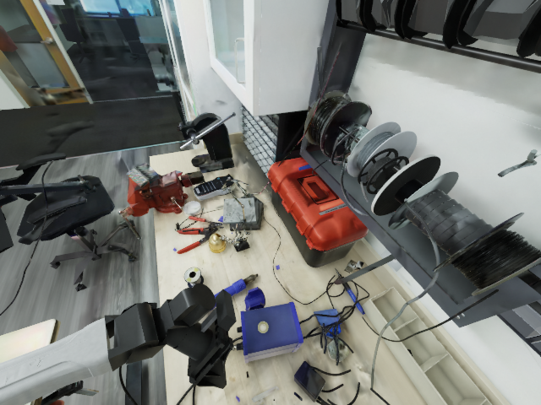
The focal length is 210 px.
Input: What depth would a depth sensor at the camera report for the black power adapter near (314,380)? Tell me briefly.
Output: Estimated at 0.533 m.
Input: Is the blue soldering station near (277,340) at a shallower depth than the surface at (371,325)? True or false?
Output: True.
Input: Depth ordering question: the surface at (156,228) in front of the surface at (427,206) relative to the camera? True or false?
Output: False.
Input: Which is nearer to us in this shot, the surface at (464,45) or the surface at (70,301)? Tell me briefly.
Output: Looks like the surface at (464,45).
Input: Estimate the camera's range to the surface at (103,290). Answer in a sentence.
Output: It's 1.563 m away.
